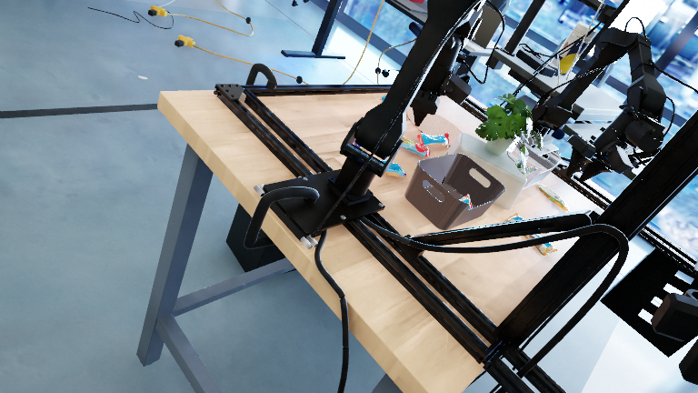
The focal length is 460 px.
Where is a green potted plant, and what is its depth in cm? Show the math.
Pixel: (503, 129)
Edges: (496, 156), (529, 107)
Apparent size = √((529 − 496)² + (156 − 107)²) = 59 px
True size ≈ 13.6 cm
Distance from the camera = focal length × true size / apparent size = 460 × 13.6 / 59 = 106.0 cm
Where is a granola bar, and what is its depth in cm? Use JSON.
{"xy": [414, 149], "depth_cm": 113.4}
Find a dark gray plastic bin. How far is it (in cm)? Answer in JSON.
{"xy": [439, 172], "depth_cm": 102.4}
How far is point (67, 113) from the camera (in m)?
2.169
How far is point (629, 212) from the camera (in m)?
0.554
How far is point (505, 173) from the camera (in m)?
1.069
